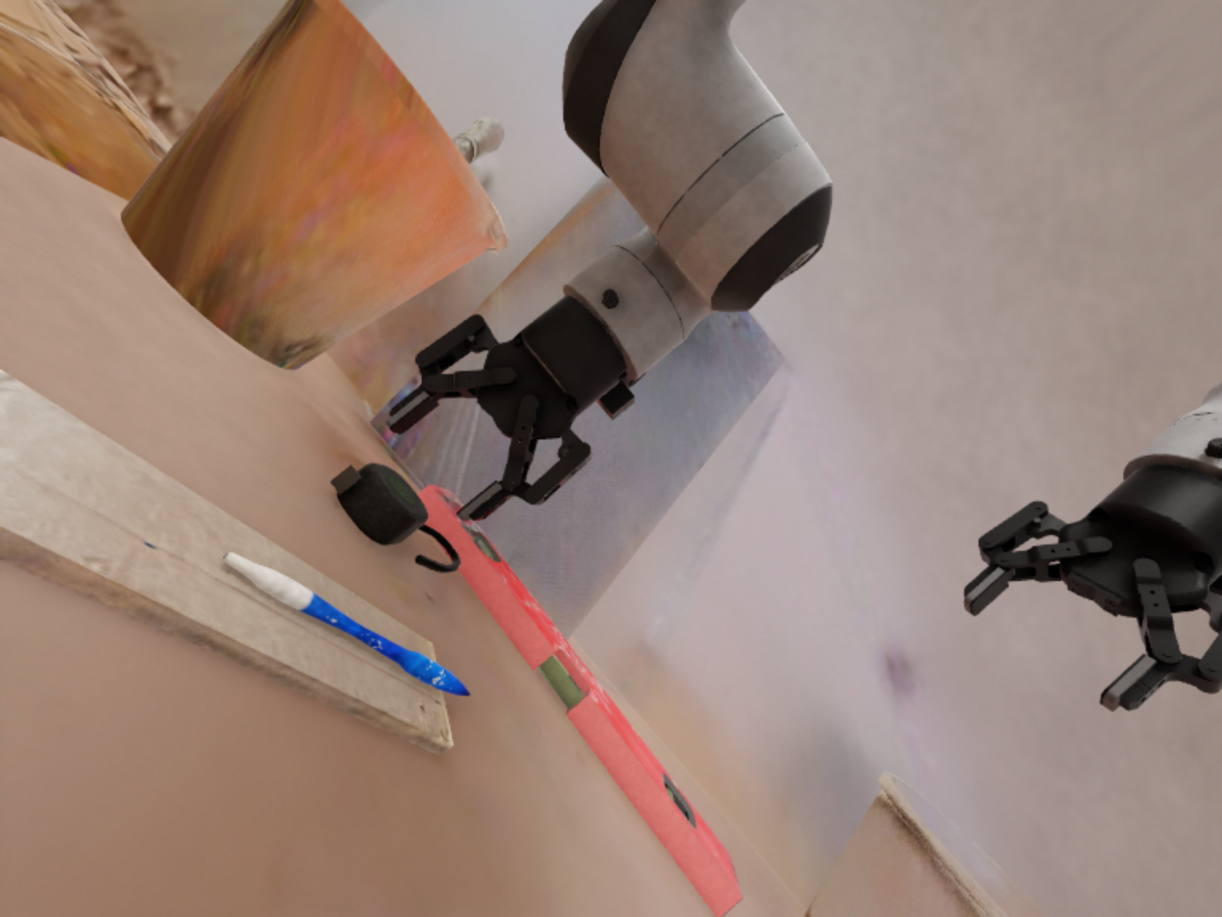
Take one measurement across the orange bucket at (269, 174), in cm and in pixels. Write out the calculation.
Real size ≈ 22.3 cm
Edges: (178, 294), (424, 102)
Size in the image = √((424 − 178)² + (294 − 102)²) = 312 px
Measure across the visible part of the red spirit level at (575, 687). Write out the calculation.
Real size ≈ 43.5 cm
Edges: (425, 487), (737, 904)
Size in the image = √((737 − 425)² + (904 − 487)²) = 521 px
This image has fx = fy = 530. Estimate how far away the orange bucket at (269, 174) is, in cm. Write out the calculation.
Distance from the camera = focal length × real size ÷ size in the image = 530 × 22.3 ÷ 312 = 37.9 cm
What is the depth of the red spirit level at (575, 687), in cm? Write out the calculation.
Distance from the camera = focal length × real size ÷ size in the image = 530 × 43.5 ÷ 521 = 44.3 cm
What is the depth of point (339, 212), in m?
0.39
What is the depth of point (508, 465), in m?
0.38
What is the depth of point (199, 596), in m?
0.19
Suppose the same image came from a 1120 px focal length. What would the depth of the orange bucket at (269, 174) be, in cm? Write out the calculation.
Distance from the camera = focal length × real size ÷ size in the image = 1120 × 22.3 ÷ 312 = 80.1 cm
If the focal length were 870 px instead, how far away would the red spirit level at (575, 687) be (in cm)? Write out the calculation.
Distance from the camera = focal length × real size ÷ size in the image = 870 × 43.5 ÷ 521 = 72.6 cm
